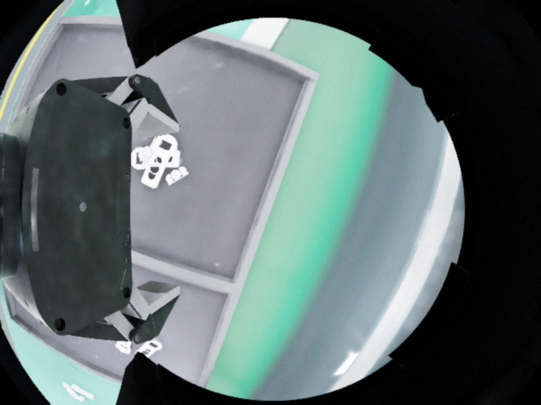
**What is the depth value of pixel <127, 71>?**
0.187 metres

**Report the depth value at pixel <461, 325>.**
0.010 metres

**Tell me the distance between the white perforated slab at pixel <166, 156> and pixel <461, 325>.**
0.235 metres

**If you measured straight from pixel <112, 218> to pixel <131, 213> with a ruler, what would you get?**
0.178 metres

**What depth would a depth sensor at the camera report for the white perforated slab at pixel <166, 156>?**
0.203 metres

